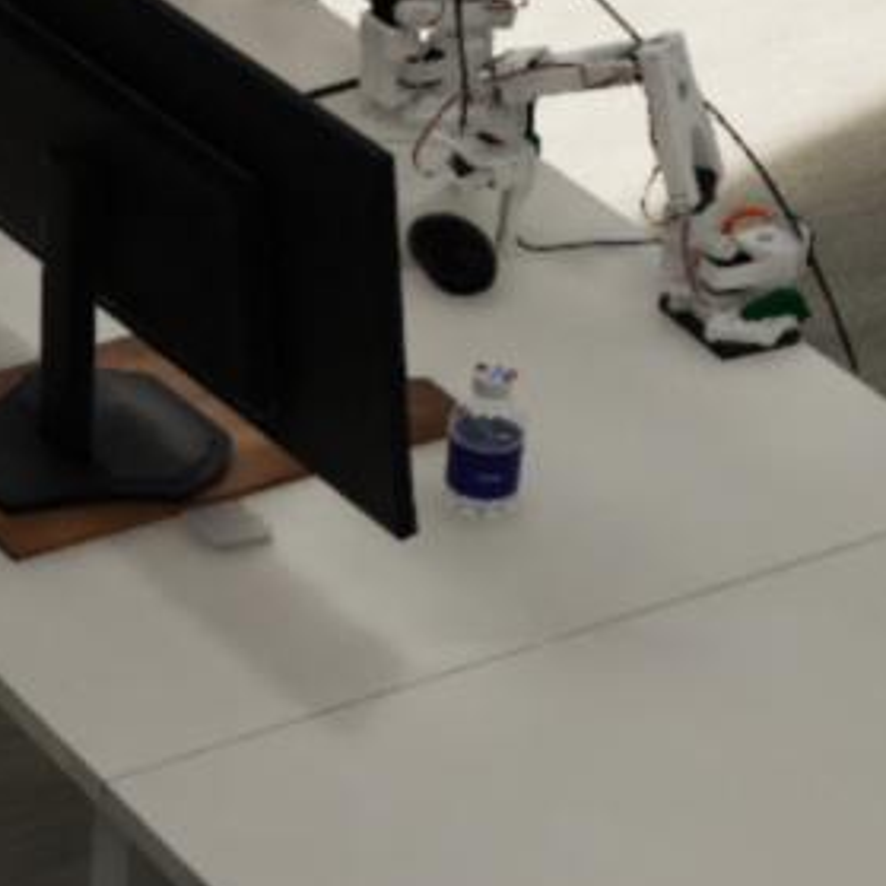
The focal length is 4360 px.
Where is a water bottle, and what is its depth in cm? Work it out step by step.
Location: (484, 446)
Edges: (477, 520), (491, 400)
Size in the image = sqrt((491 - 477)^2 + (520 - 400)^2) = 121 px
Actual size ≈ 9.9 cm
Distance = focal length * actual size / size in the image = 4360 * 9.9 / 121 = 356.7 cm
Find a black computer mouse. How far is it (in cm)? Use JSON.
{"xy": [462, 255], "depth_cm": 374.7}
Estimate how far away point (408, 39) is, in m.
3.961
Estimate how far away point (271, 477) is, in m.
3.445
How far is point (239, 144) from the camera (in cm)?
315.9
